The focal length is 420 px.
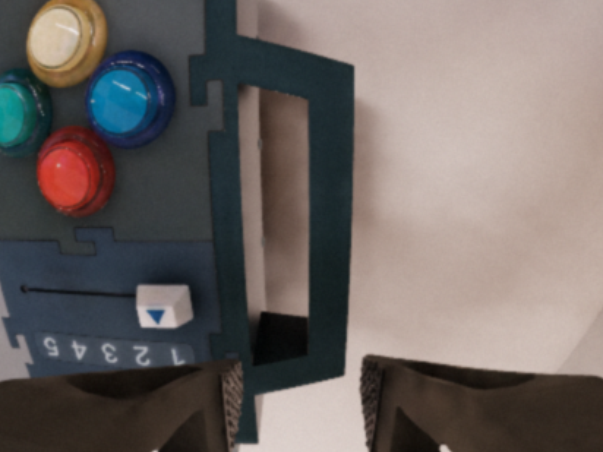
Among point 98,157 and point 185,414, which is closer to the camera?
point 185,414

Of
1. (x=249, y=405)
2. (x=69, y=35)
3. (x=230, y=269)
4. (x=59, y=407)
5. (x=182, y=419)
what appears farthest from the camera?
(x=249, y=405)

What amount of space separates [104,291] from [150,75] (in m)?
0.083

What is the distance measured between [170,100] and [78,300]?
0.089 meters

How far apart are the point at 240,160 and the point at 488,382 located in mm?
102

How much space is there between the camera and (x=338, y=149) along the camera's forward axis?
0.438ft

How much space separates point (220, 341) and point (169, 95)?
0.092m

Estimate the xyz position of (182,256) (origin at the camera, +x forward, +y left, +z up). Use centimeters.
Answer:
(14.5, 4.2, -1.1)

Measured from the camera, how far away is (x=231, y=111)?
12.9cm

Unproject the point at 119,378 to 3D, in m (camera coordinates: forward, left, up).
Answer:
(0.066, 0.032, -0.027)

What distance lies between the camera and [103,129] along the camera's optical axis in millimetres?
123

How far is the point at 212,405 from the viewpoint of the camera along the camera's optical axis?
8.2cm

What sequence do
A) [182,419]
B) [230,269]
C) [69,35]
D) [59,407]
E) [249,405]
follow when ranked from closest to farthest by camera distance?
[59,407]
[182,419]
[69,35]
[230,269]
[249,405]

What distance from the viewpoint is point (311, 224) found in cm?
14.1

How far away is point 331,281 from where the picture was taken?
5.82 inches

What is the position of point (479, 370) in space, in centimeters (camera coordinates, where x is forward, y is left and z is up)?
(6.8, -3.2, -2.6)

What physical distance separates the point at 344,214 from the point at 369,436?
0.074 meters

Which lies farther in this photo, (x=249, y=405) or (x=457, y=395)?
(x=249, y=405)

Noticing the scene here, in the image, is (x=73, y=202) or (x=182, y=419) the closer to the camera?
(x=182, y=419)

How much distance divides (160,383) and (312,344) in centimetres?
8.7

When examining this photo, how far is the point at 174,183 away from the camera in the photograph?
136mm

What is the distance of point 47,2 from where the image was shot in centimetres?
11.5

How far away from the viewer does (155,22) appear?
0.119m
